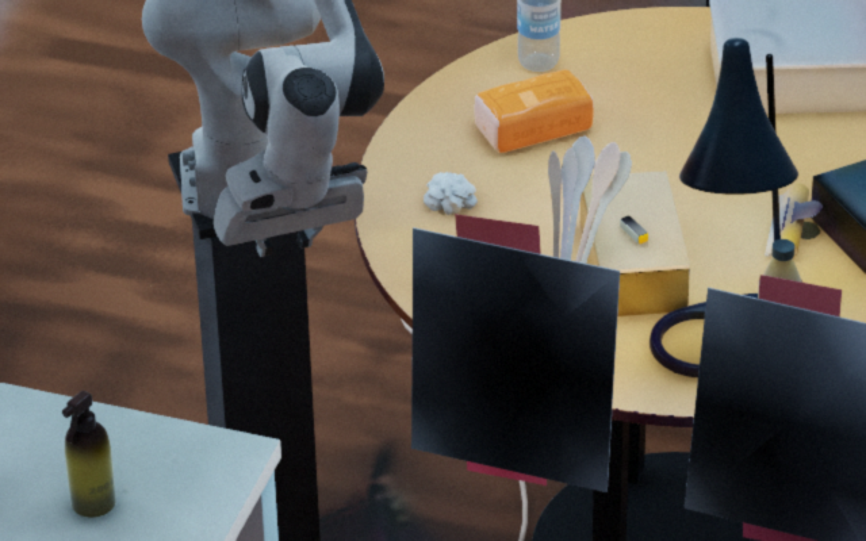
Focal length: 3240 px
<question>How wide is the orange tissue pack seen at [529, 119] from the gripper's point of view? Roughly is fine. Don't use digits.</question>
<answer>ten centimetres</answer>
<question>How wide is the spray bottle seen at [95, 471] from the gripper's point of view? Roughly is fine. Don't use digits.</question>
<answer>six centimetres</answer>
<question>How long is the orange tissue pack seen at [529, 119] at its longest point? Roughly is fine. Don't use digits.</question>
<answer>eighteen centimetres</answer>
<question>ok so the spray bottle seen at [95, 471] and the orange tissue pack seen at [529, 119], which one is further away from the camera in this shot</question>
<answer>the orange tissue pack</answer>
